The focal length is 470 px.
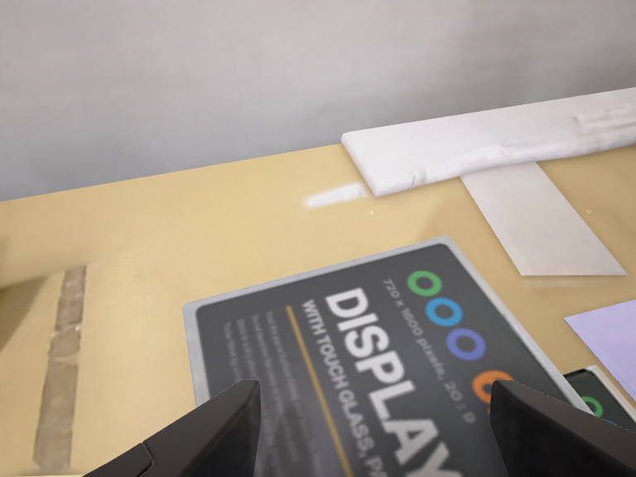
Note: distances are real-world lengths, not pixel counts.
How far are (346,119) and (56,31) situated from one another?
14.99 inches

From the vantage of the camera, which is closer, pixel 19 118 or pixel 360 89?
pixel 19 118

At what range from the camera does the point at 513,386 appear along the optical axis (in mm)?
97

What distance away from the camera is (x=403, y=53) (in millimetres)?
661

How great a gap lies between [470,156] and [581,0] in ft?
1.165

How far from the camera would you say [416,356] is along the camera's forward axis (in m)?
0.138

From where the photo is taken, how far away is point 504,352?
5.44 inches

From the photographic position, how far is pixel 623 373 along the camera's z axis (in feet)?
1.161

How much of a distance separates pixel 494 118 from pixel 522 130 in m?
0.040

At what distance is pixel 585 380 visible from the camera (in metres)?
0.242

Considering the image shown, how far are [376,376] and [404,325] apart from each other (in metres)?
0.020

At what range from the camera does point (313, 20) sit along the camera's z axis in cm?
59.6

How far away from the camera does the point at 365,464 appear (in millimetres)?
116

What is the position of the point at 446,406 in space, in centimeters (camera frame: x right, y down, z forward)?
(3.4, 4.5, 12.6)

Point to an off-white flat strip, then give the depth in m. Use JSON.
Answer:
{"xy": [556, 233], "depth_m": 0.464}

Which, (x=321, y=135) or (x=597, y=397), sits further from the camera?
(x=321, y=135)

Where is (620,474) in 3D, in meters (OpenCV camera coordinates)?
(0.040, 0.031, 0.063)
